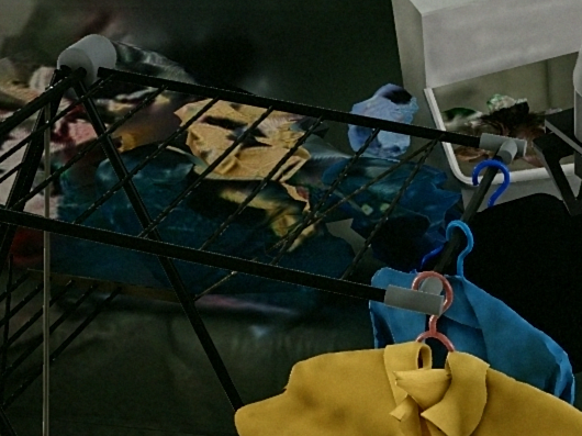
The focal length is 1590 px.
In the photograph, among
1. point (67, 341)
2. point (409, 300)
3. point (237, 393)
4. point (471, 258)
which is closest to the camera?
point (409, 300)

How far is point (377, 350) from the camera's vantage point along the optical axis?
199.7 cm

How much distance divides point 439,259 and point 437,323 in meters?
0.231

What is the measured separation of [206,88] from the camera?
247.7cm

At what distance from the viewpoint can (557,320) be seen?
2.320 m

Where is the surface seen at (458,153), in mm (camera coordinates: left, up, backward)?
(-298, 115, -2836)

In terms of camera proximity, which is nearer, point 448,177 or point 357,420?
point 357,420

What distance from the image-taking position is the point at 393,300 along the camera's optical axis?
6.120 feet

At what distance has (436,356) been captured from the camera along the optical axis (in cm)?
220.6

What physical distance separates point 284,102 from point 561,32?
1.841 ft

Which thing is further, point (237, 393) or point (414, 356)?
point (237, 393)

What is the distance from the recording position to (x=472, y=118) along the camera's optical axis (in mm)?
2878

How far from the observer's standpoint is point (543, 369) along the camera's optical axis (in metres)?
2.019

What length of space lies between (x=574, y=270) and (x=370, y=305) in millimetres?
295

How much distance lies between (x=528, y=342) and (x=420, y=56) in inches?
32.49

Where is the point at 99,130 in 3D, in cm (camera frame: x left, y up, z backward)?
(30.3, 13.9, -253.2)

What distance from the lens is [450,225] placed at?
207.3cm
